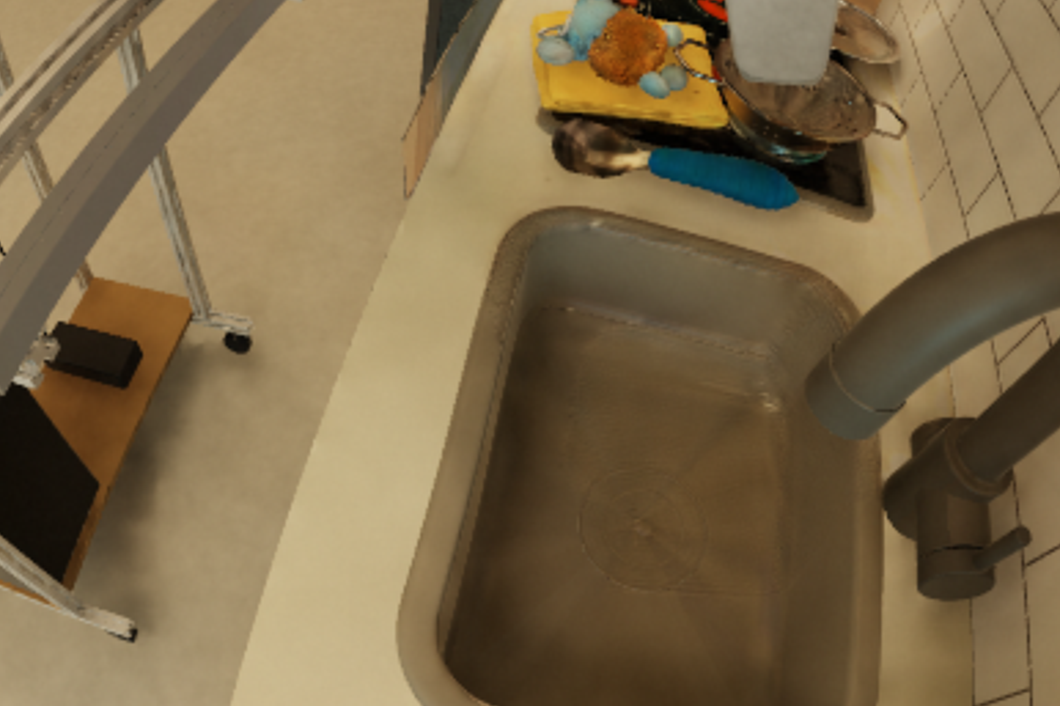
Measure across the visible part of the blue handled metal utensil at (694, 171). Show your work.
True size ≈ 13.1 cm
Opposite edges: (552, 140), (798, 195)
Size in pixels = sqrt((798 - 552)^2 + (195 - 140)^2) = 252 px
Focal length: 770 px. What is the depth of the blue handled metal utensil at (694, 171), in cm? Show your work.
Distance from the camera = focal length * true size / size in pixels = 770 * 13.1 / 252 = 40.0 cm
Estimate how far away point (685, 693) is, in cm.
32.3
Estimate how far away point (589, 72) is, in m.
0.40
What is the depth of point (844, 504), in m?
0.32
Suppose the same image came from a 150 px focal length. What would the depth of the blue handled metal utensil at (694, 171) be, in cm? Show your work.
Distance from the camera = focal length * true size / size in pixels = 150 * 13.1 / 252 = 7.8 cm
